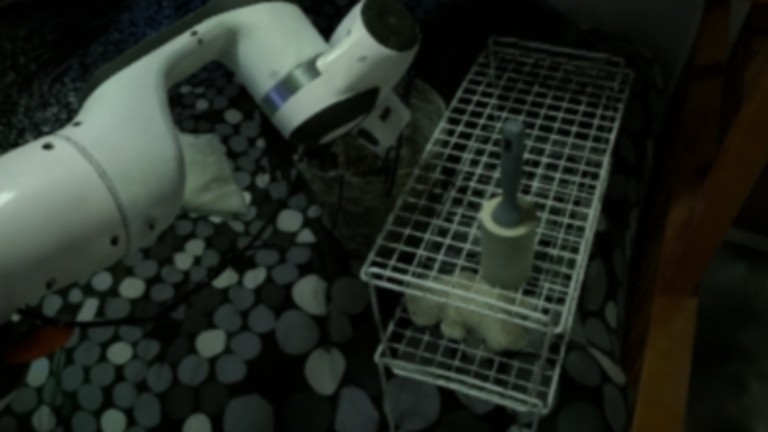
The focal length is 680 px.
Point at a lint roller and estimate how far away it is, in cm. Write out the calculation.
Pixel: (507, 245)
Edges: (485, 204), (531, 204)
Apparent size = 531 - 485 = 46 px
Real size ≈ 5.2 cm
Depth = focal length × real size / apparent size = 680 × 5.2 / 46 = 76.9 cm
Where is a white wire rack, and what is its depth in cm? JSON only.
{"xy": [410, 367], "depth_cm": 93.3}
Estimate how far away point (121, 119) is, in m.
0.54
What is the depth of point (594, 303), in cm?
130.9
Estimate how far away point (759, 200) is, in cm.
226.5
